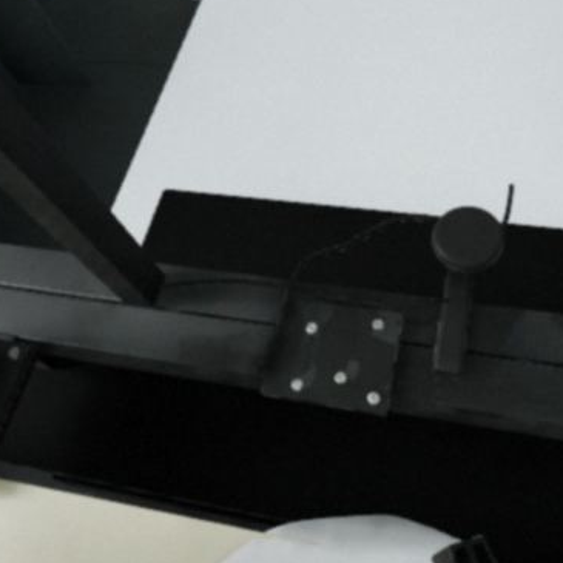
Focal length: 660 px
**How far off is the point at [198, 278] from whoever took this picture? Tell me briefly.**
About 57.1 centimetres.

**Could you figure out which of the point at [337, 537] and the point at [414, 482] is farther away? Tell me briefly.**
Looks like the point at [414, 482].

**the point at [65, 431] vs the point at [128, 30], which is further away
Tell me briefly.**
Probably the point at [128, 30].

